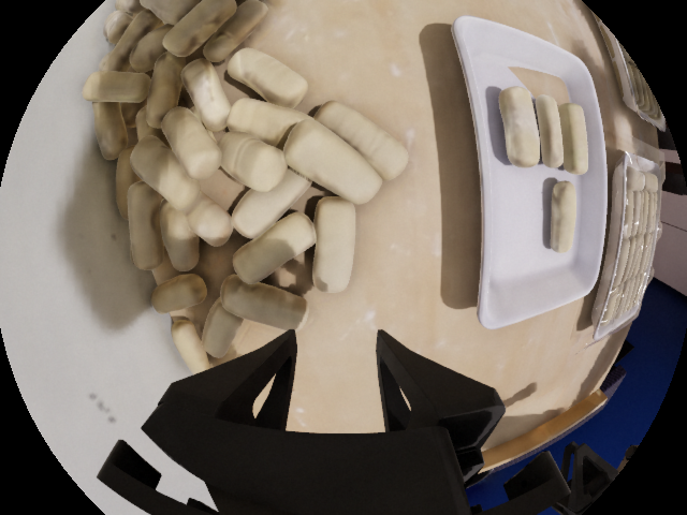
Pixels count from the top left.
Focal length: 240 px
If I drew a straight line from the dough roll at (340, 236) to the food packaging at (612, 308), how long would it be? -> Somewhere around 34.6 centimetres.
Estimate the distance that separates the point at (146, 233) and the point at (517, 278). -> Around 30.1 centimetres.
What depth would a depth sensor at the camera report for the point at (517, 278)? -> About 17.7 centimetres from the camera.
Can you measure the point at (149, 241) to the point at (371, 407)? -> Roughly 26.8 centimetres in a straight line.
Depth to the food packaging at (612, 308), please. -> Its depth is about 16.0 centimetres.
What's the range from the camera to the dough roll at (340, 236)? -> Depth: 15.0 centimetres.
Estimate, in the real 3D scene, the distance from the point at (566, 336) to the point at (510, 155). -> Best guess: 26.4 centimetres.
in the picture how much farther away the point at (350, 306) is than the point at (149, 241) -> 5.9 centimetres more distance.
